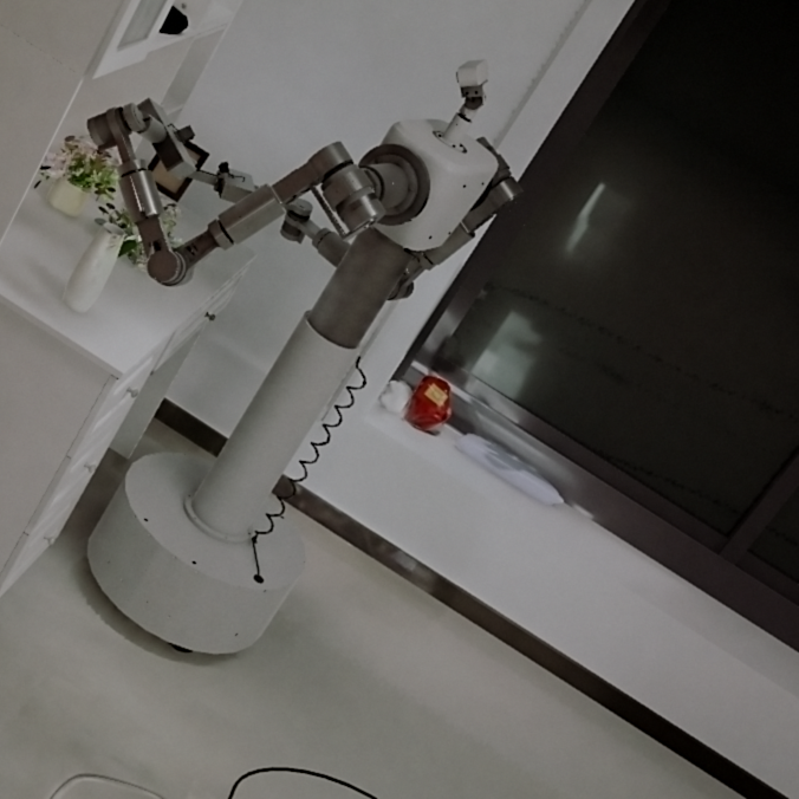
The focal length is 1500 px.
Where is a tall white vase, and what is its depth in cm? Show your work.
Pixel: (97, 257)
Opposite edges: (72, 310), (115, 224)
Size in the image = sqrt((115 - 72)^2 + (310 - 224)^2) = 96 px
Physical size ≈ 21.0 cm
Distance from the camera = focal length * physical size / size in the image = 1500 * 21.0 / 96 = 328.1 cm
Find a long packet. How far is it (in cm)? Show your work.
Pixel: (479, 445)
Opposite edges: (460, 437), (562, 502)
Size in the image = sqrt((562 - 460)^2 + (502 - 437)^2) = 121 px
Physical size ≈ 37.3 cm
Distance from the camera = focal length * physical size / size in the image = 1500 * 37.3 / 121 = 462.4 cm
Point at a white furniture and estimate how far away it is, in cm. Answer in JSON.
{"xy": [109, 397], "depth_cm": 321.8}
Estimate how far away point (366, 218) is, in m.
2.994
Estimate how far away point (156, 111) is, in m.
3.190
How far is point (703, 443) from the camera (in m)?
4.637
